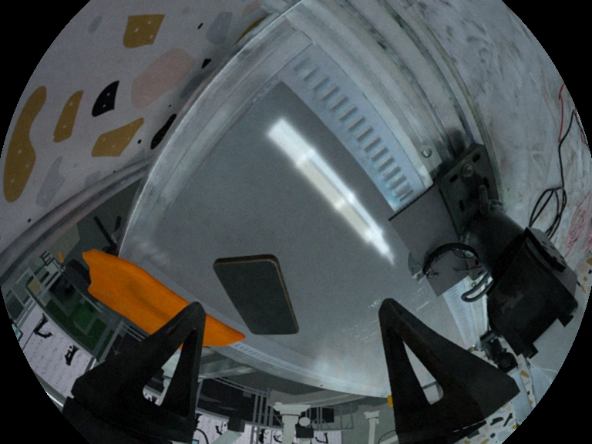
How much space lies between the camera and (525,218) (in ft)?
0.591

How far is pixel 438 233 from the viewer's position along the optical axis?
0.194 metres

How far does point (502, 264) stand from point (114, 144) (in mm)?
362

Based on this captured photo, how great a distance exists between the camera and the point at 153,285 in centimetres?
24.8

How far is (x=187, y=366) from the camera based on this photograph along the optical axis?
74 mm

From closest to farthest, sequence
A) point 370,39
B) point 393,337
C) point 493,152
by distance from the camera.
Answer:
point 393,337 → point 370,39 → point 493,152

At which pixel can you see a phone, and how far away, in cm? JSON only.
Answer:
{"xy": [257, 307], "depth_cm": 25.2}

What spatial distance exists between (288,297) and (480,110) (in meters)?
0.300

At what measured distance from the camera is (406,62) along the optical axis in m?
0.117

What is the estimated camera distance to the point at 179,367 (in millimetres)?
73

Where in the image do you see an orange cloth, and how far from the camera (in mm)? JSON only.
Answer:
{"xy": [129, 281], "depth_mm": 256}

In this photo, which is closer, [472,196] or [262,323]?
[472,196]

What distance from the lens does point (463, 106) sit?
0.128 metres

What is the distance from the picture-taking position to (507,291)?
0.097m

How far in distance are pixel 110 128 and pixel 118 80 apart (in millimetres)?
43

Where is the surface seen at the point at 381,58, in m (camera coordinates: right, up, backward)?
(0.067, 0.128, -0.119)

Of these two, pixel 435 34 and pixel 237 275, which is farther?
pixel 237 275

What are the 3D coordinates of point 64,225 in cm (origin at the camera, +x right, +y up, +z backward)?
(-19.9, -0.3, -9.9)

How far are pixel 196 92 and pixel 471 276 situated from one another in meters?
0.392
